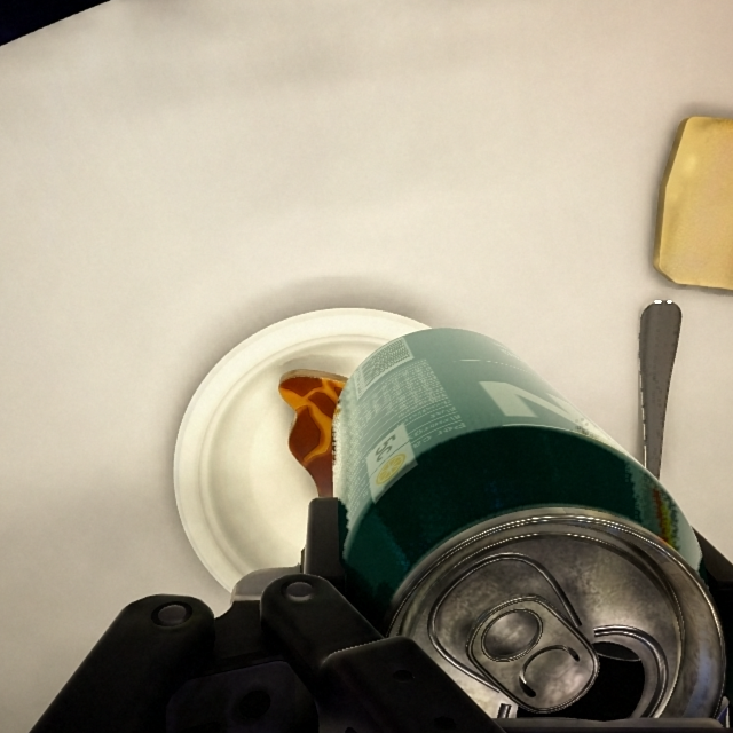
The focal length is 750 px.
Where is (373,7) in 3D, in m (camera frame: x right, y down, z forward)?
(0.003, -0.147, 0.301)

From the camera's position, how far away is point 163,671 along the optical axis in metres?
0.097

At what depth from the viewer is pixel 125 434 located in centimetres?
33.8

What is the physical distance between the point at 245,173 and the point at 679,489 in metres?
0.247

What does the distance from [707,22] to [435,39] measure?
0.371ft

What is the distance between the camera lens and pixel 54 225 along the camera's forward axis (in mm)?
315

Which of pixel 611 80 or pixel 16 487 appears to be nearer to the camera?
pixel 611 80

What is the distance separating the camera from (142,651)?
0.099 m

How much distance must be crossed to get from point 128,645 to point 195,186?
246mm

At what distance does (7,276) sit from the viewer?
320mm

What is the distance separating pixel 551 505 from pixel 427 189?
0.230 meters

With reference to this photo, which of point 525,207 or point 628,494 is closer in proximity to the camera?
point 628,494

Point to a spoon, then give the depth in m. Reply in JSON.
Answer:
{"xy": [659, 340], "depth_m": 0.335}

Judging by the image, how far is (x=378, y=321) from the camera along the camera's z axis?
313 mm

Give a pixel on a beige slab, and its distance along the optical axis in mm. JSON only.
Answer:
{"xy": [719, 182], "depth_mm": 316}

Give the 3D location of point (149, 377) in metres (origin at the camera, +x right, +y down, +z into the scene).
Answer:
(-0.097, 0.005, 0.333)

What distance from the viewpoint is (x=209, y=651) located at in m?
0.106

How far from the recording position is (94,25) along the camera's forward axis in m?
0.298

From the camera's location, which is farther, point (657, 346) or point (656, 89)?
point (657, 346)
